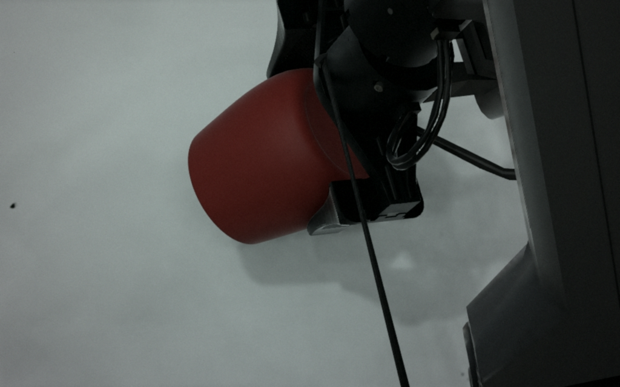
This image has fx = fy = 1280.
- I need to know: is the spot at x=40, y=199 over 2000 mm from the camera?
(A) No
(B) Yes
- A
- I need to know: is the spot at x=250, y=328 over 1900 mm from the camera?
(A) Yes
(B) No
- B
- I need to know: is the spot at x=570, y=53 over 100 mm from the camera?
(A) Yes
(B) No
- A
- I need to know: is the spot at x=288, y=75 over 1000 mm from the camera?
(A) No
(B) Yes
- A
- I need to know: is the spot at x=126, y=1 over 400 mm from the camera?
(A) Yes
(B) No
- A
